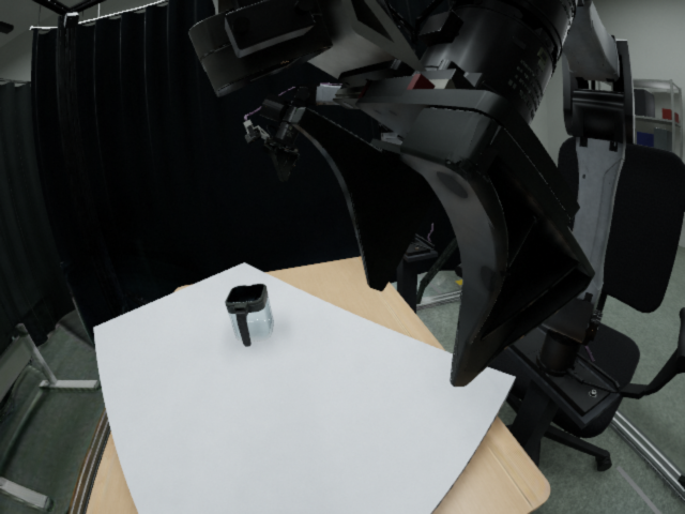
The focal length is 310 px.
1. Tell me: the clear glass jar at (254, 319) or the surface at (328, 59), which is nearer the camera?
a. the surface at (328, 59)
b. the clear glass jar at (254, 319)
a.
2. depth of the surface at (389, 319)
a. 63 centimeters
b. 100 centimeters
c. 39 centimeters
a.
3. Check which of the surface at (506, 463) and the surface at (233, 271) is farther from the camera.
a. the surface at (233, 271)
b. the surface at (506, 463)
a.
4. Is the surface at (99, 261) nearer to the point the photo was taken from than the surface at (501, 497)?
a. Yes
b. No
b.
